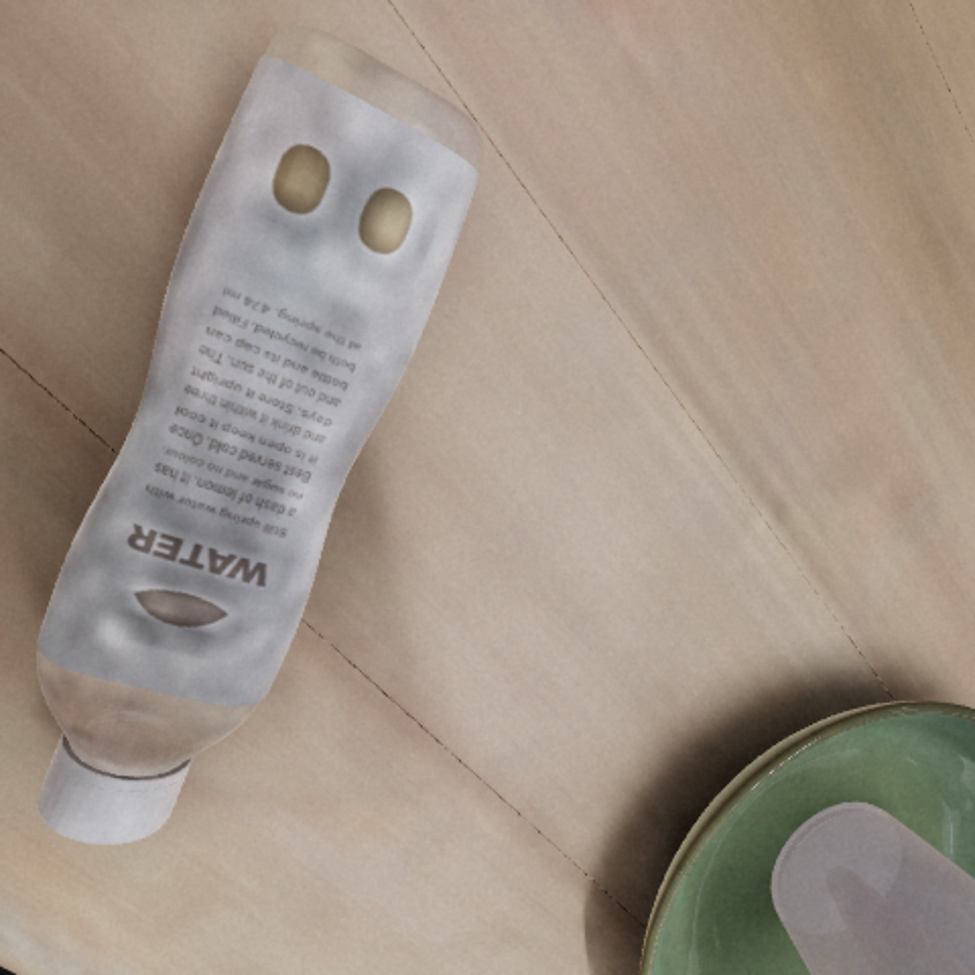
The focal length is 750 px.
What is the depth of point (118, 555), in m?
0.18
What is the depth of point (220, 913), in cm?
26.3
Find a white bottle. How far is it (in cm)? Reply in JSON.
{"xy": [202, 642], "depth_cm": 18.5}
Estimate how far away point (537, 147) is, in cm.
23.7
